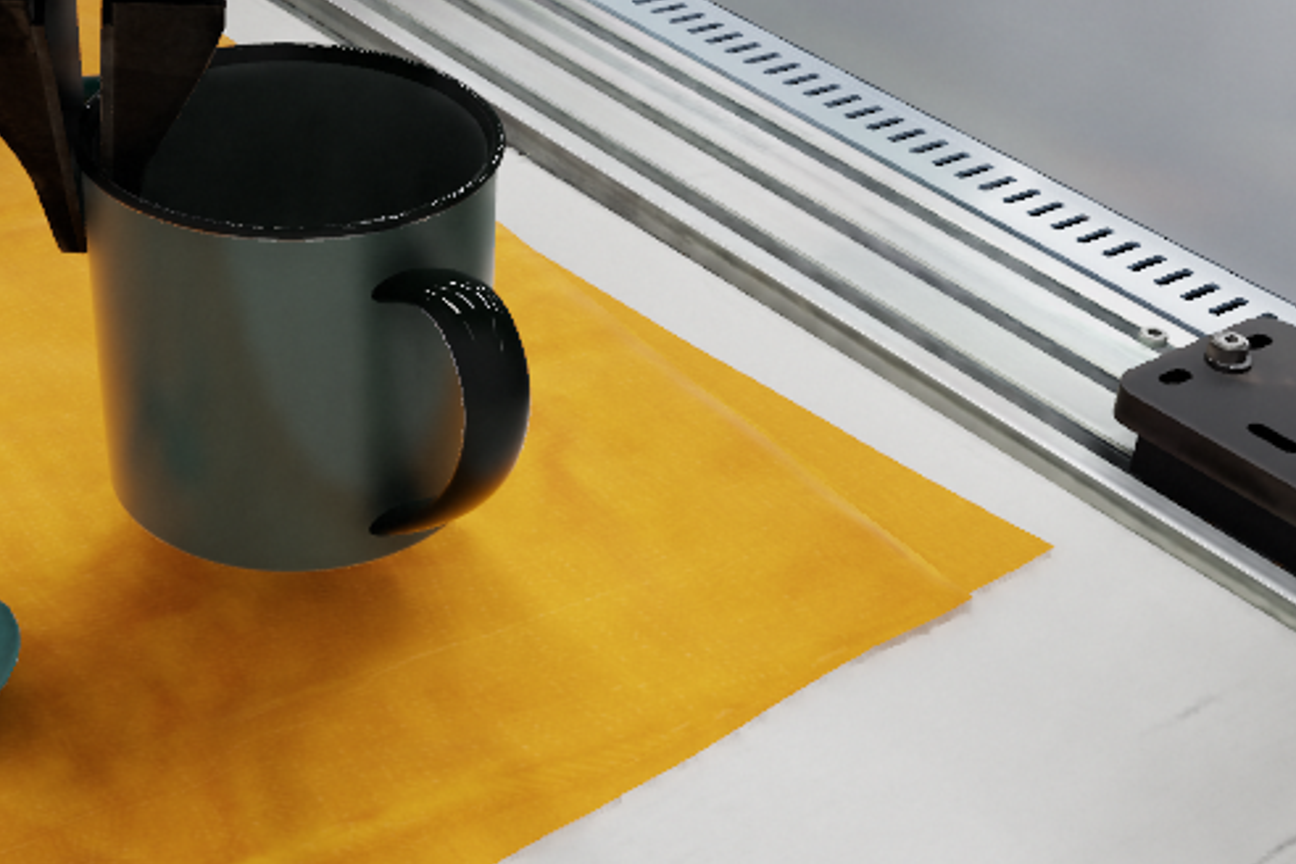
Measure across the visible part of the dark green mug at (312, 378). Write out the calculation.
True size ≈ 12.2 cm
Opposite edges: (279, 42), (332, 568)
Size in the image = √((332 − 279)² + (568 − 42)²) = 529 px
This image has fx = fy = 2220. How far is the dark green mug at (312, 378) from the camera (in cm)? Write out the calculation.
Depth = focal length × true size ÷ size in the image = 2220 × 12.2 ÷ 529 = 51.2 cm
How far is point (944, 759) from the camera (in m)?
0.496
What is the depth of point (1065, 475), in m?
0.608
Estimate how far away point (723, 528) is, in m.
0.558
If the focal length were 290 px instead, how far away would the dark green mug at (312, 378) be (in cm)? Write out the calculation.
Depth = focal length × true size ÷ size in the image = 290 × 12.2 ÷ 529 = 6.7 cm
